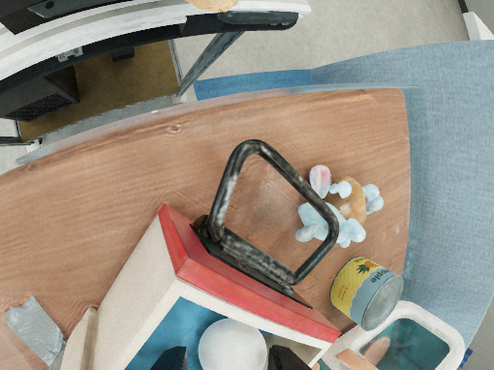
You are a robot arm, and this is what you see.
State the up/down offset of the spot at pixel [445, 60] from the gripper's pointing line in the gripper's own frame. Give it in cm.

27 cm up

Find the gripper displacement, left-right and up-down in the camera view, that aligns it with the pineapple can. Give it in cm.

13 cm right and 2 cm up

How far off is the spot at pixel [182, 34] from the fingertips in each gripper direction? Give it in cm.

3 cm left, 23 cm up and 3 cm forward

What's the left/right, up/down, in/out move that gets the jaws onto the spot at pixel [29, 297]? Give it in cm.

15 cm left, 2 cm up and 2 cm forward

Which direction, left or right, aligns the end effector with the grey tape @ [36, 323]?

Left

